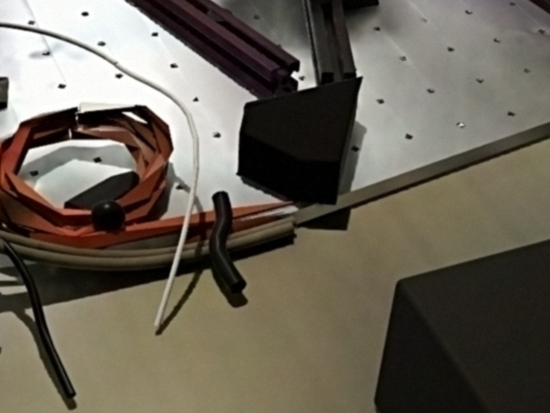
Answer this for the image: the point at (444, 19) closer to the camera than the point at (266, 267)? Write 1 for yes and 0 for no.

0

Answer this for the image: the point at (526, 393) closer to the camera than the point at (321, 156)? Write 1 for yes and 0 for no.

1

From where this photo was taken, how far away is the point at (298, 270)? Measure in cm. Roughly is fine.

63 centimetres

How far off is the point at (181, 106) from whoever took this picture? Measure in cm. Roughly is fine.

63 centimetres

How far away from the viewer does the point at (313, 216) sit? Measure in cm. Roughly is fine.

66 centimetres

